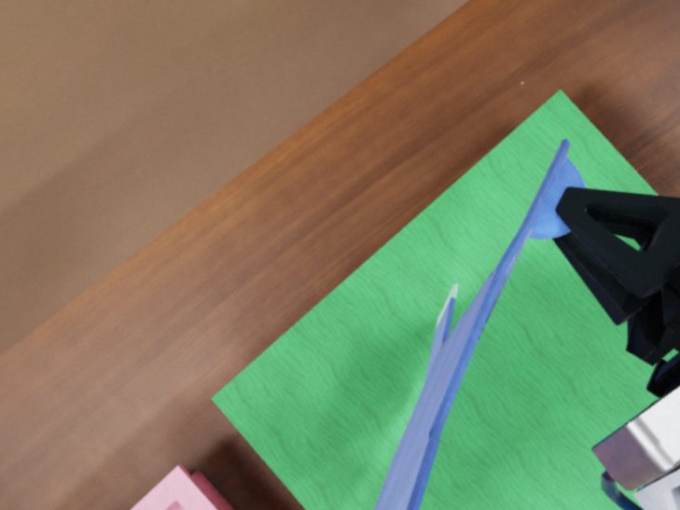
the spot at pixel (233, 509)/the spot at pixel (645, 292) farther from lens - The spot at pixel (233, 509)
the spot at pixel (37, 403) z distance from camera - 34 inches
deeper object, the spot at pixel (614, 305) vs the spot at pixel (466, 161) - The spot at pixel (466, 161)
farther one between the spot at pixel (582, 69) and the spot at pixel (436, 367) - The spot at pixel (582, 69)
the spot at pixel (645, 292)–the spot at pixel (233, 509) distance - 24 inches
